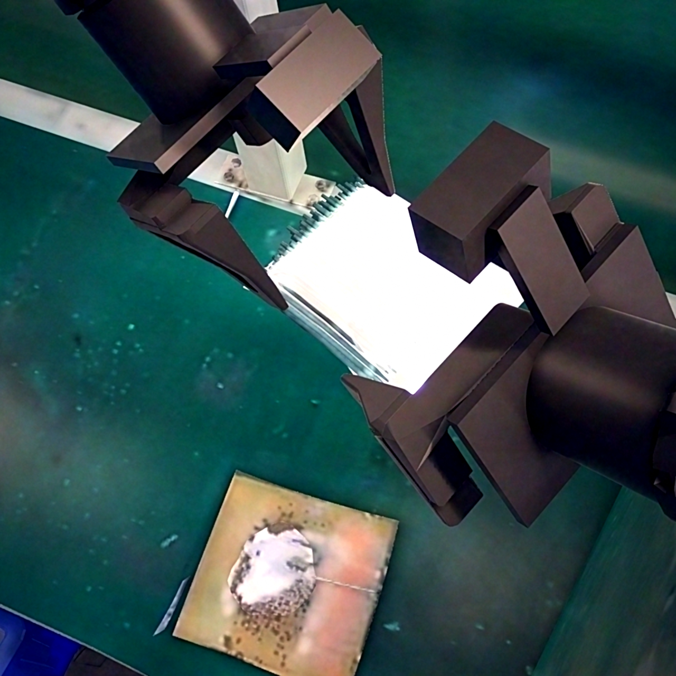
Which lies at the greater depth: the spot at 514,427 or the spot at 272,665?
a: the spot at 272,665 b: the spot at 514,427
a

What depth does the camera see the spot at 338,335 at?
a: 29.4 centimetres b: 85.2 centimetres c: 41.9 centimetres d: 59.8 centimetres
c

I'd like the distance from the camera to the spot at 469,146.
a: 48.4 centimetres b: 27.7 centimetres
b

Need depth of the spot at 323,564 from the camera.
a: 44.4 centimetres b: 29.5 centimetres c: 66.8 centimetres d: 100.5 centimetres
c

